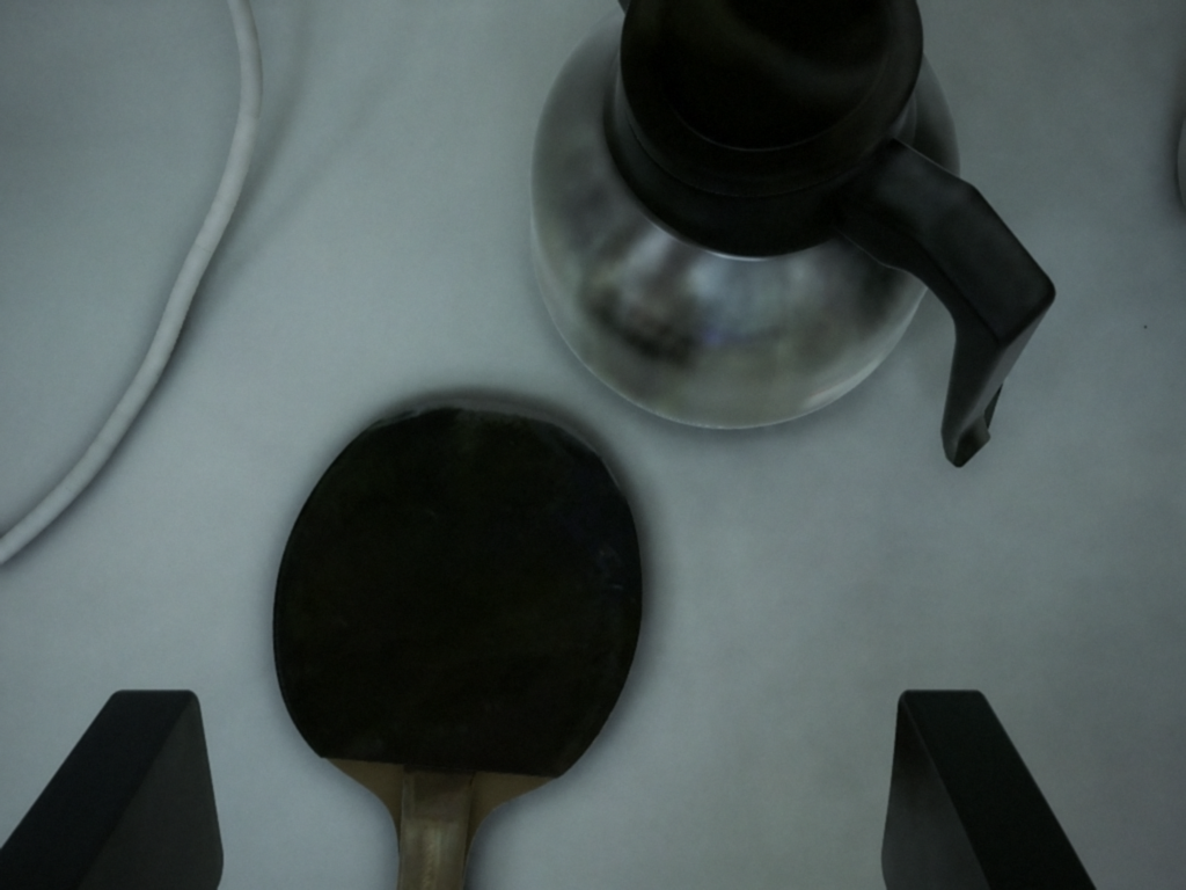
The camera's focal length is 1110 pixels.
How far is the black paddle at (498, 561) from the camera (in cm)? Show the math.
True size ≈ 16.4 cm
Endpoints: (324, 757), (597, 452)
Size in the image = √((597 - 324)² + (757 - 452)²) = 409 px
Depth = focal length · true size / size in the image = 1110 · 16.4 / 409 = 44.5 cm
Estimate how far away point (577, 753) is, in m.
0.435
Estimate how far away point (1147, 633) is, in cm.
45.1
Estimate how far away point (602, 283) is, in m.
0.383
